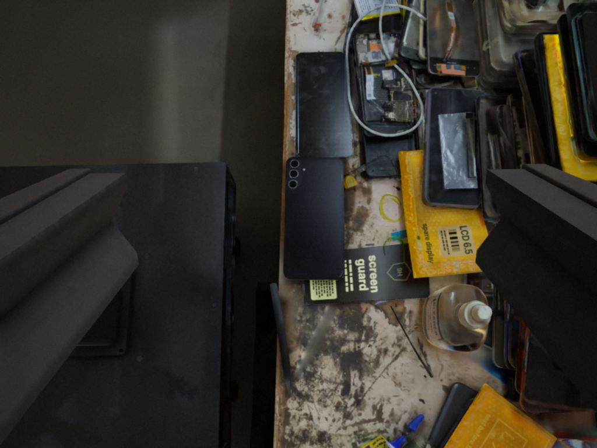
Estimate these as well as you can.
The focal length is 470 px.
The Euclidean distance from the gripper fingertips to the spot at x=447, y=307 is four hundred eight millimetres.
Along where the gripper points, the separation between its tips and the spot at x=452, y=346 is two hundred ninety-nine millimetres.
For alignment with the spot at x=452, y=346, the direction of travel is right.
